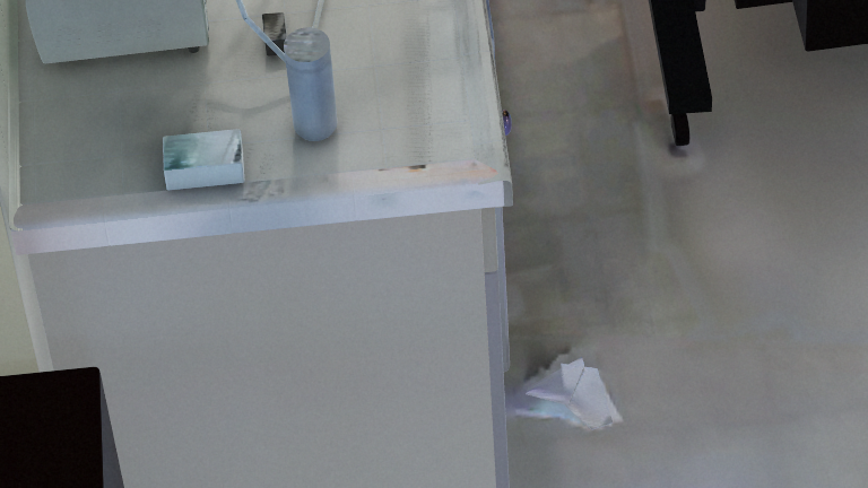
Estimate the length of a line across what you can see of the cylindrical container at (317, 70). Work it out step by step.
Actual span ≈ 5.5 cm
Edges: (289, 86), (333, 81)
Span in pixels = √((333 − 289)² + (86 − 81)²) = 44 px
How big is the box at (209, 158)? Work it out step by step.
Actual span ≈ 10.0 cm
Edges: (163, 163), (242, 155)
Span in pixels = √((242 − 163)² + (163 − 155)²) = 79 px
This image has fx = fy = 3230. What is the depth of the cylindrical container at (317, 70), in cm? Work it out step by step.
Depth = focal length × actual span ÷ span in pixels = 3230 × 5.5 ÷ 44 = 403.8 cm
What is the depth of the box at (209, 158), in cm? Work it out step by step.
Depth = focal length × actual span ÷ span in pixels = 3230 × 10.0 ÷ 79 = 408.9 cm
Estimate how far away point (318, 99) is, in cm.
405.0
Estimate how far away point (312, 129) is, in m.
4.092
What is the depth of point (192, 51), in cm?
422.3
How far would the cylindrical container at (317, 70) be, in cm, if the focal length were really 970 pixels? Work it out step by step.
Depth = focal length × actual span ÷ span in pixels = 970 × 5.5 ÷ 44 = 121.2 cm
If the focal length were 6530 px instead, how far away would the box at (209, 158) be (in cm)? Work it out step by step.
Depth = focal length × actual span ÷ span in pixels = 6530 × 10.0 ÷ 79 = 826.6 cm
